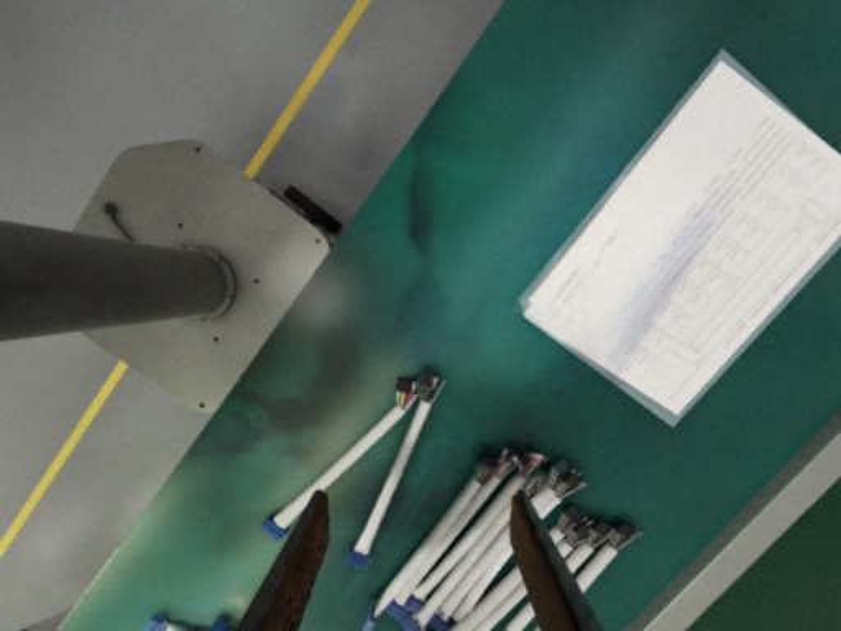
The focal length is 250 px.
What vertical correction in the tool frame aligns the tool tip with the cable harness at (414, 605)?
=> down 25.6 cm
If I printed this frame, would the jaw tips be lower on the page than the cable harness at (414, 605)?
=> no
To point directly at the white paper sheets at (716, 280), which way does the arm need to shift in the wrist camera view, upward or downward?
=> up
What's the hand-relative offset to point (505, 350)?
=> right 9.0 cm, up 3.6 cm and forward 15.7 cm
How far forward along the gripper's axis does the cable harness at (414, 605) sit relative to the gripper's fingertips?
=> 13.5 cm
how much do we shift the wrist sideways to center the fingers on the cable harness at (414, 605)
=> left 0.6 cm
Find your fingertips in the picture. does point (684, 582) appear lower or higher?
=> lower
